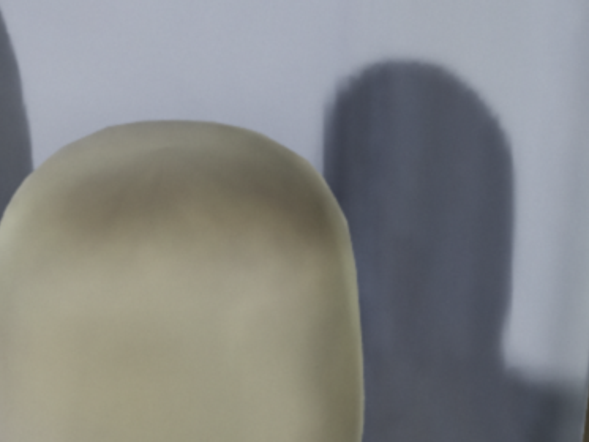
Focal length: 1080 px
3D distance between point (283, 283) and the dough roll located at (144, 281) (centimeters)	0.9
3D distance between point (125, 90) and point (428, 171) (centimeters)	3.9
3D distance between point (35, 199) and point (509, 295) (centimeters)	6.6
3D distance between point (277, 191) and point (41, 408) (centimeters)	2.1
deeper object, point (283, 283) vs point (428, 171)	point (428, 171)
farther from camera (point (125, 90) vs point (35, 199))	point (125, 90)
